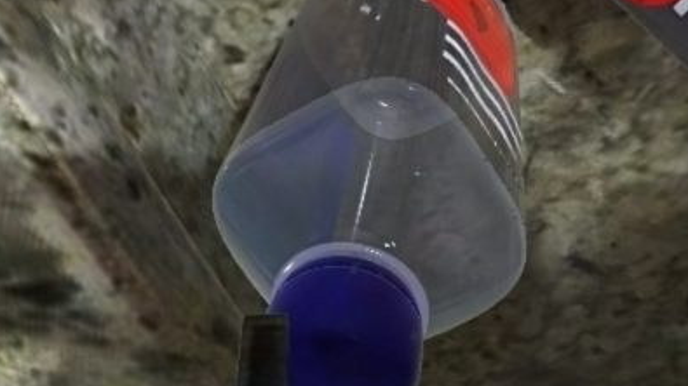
<question>How far is the clear bottle at column 359, row 79 from my fingertips?</question>
<answer>~6.6 cm</answer>
<question>If we only count the gripper's forward direction, how far is point column 47, row 226 from the fingertips?</question>
<answer>~7.4 cm</answer>
<question>The gripper needs to line up with point column 6, row 143; what side-to-side move does that take?</question>
<answer>left by 10.7 cm</answer>
<question>Determine whether point column 47, row 226 is positioned to the right of the gripper in the frame. (Y/N)</question>
<answer>N</answer>
<question>Tell me whether the hand should shift up or down, as the wrist camera sees it, to point at point column 6, row 143.</question>
<answer>up</answer>
